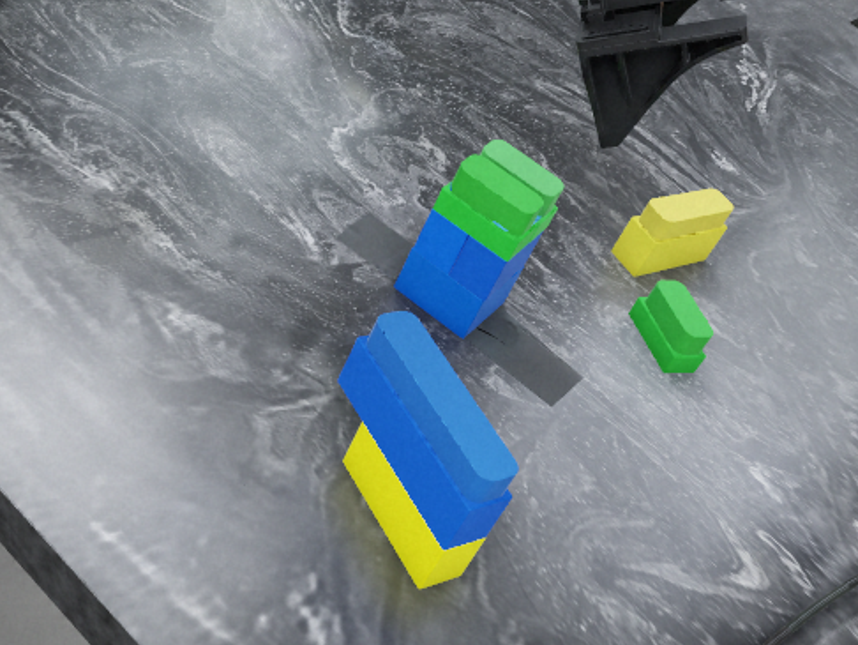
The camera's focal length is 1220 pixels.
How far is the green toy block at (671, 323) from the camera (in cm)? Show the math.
Real span ≈ 6.8 cm
Endpoints: (651, 290), (697, 367)
Span in the image = √((697 - 651)² + (367 - 290)²) = 90 px
Depth = focal length · real span / span in the image = 1220 · 6.8 / 90 = 92.2 cm
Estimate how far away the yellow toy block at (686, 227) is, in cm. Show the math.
Real span ≈ 9.9 cm
Endpoints: (614, 244), (727, 218)
Span in the image = √((727 - 614)² + (244 - 218)²) = 116 px
Depth = focal length · real span / span in the image = 1220 · 9.9 / 116 = 104.1 cm
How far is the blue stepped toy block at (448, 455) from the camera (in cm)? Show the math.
Real span ≈ 12.9 cm
Endpoints: (370, 331), (492, 526)
Span in the image = √((492 - 370)² + (526 - 331)²) = 230 px
Depth = focal length · real span / span in the image = 1220 · 12.9 / 230 = 68.4 cm
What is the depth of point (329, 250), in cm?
86.9
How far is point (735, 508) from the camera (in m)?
0.840
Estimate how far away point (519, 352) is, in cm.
86.9
